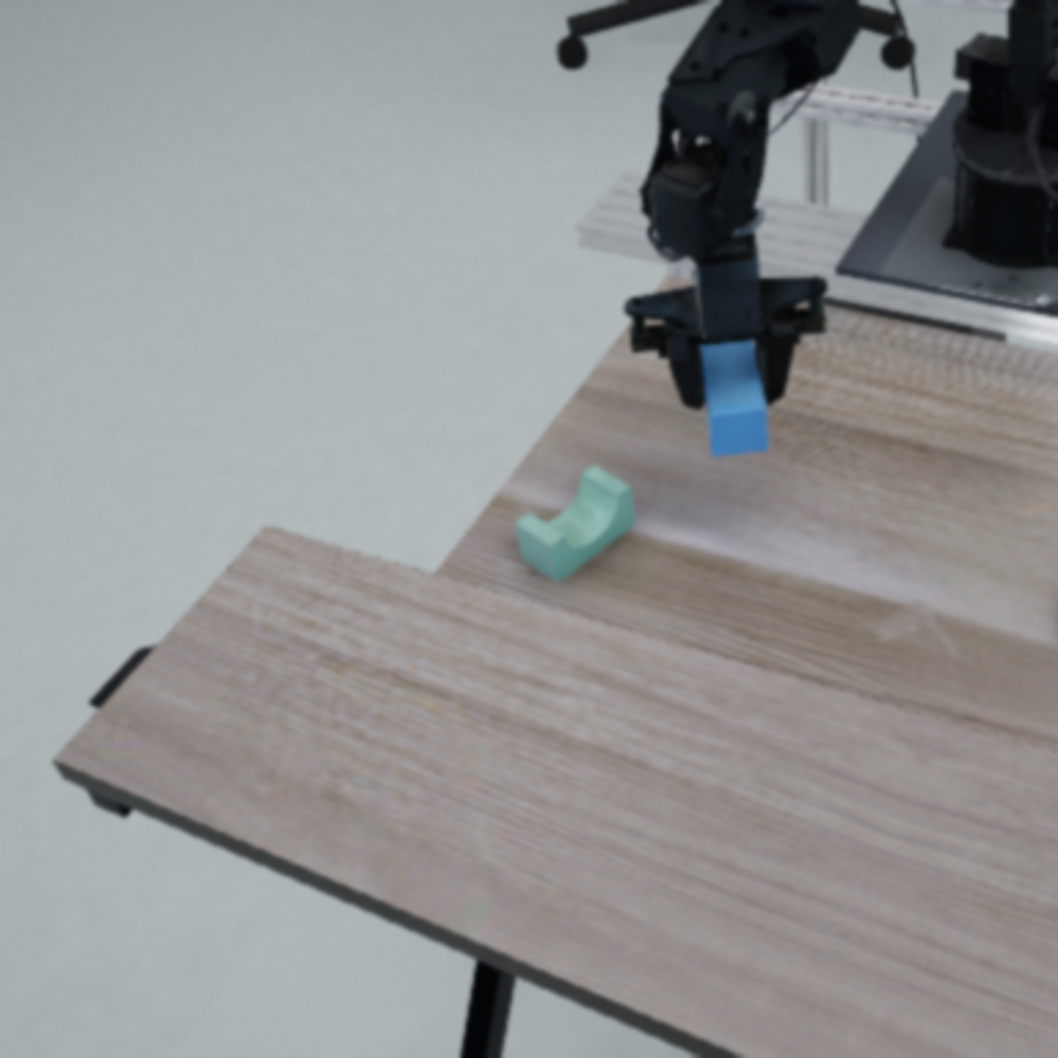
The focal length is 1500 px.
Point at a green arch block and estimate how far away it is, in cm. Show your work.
Location: (596, 513)
Edges: (524, 562), (628, 485)
Size in pixels = √((628 − 524)² + (562 − 485)²) = 129 px
Real size ≈ 7.2 cm
Distance = focal length × real size ÷ size in pixels = 1500 × 7.2 ÷ 129 = 83.7 cm
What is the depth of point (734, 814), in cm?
54.8
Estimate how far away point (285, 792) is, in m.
0.58
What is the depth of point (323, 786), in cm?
57.9
